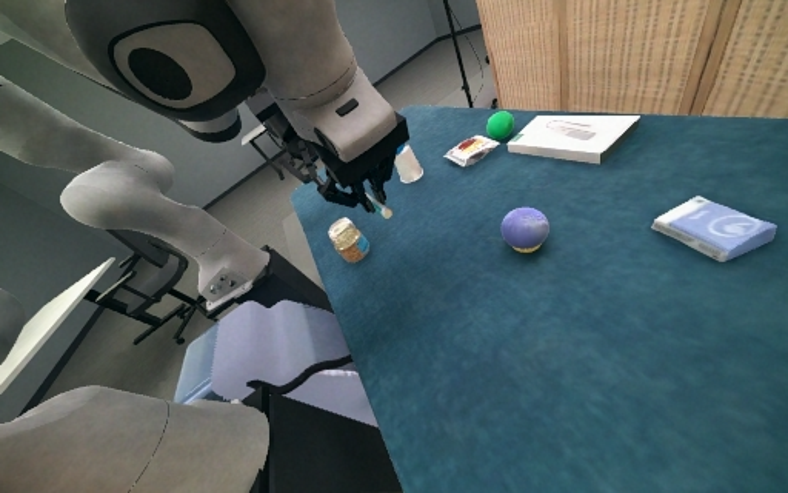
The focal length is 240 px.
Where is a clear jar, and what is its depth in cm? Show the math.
Position in the image: (359, 248)
Endpoints: (336, 229), (363, 257)
Size in the image = sqrt((363 - 336)**2 + (257 - 229)**2) = 39 px
Actual size ~ 9.2 cm
Depth = focal length * actual size / size in the image = 240 * 9.2 / 39 = 56.6 cm
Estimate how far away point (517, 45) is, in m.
1.21
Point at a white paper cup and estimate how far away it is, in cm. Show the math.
Position in the image: (408, 164)
Endpoints: (400, 153), (414, 180)
Size in the image = sqrt((414 - 400)**2 + (180 - 153)**2) = 30 px
Actual size ~ 8.0 cm
Depth = focal length * actual size / size in the image = 240 * 8.0 / 30 = 64.0 cm
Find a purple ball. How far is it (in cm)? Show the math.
Position in the image: (519, 233)
Endpoints: (525, 208), (525, 249)
Size in the image = 249 - 208 = 41 px
Actual size ~ 5.8 cm
Depth = focal length * actual size / size in the image = 240 * 5.8 / 41 = 34.0 cm
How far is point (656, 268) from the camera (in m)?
0.30
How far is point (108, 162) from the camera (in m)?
0.50
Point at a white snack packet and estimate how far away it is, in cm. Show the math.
Position in the image: (476, 151)
Endpoints: (455, 161), (489, 138)
Size in the image = sqrt((489 - 455)**2 + (161 - 138)**2) = 41 px
Actual size ~ 9.6 cm
Depth = focal length * actual size / size in the image = 240 * 9.6 / 41 = 56.2 cm
